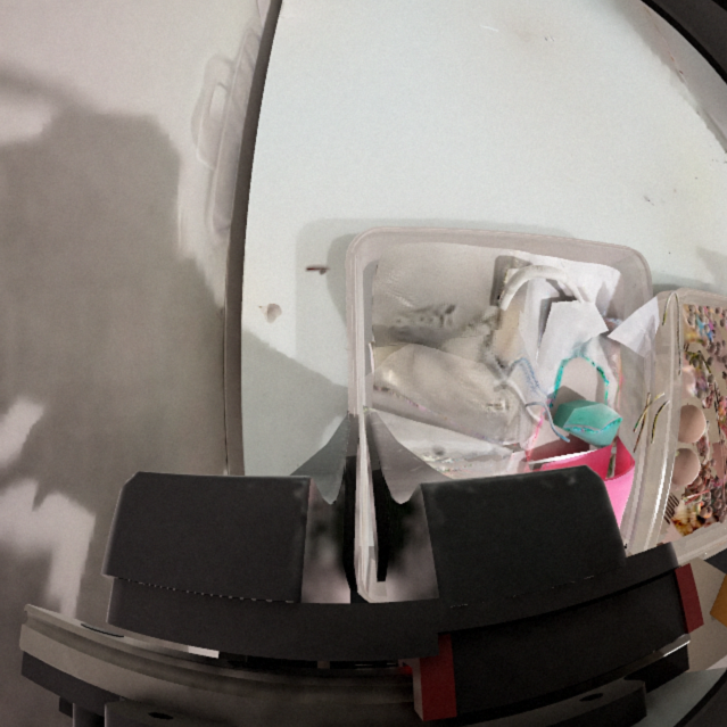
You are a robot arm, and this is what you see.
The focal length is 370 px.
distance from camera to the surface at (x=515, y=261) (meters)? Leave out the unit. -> 0.141
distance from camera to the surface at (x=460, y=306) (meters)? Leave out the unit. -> 0.142
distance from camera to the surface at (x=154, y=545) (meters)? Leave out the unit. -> 0.027
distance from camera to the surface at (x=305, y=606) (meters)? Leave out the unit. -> 0.025
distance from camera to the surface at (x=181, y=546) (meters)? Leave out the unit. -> 0.027
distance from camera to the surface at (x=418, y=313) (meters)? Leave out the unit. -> 0.143
